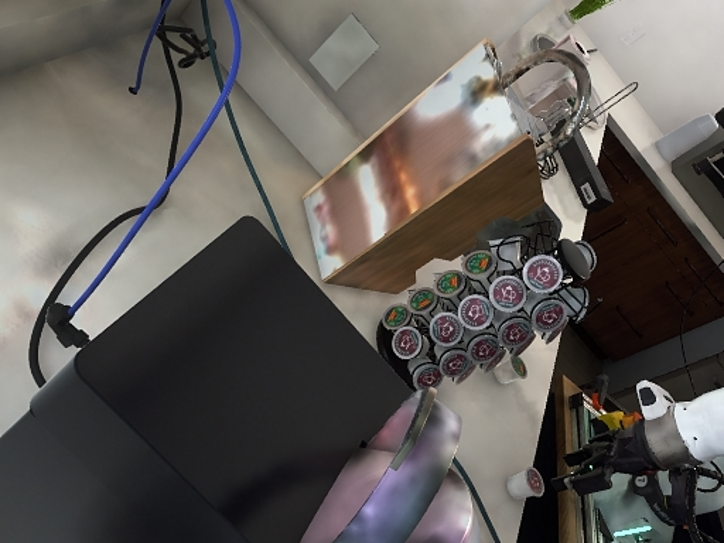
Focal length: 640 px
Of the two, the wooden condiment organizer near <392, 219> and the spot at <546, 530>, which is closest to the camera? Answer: The wooden condiment organizer near <392, 219>
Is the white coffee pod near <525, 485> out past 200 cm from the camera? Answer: No
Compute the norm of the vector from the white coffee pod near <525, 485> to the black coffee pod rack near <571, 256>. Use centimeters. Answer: 42.8 cm
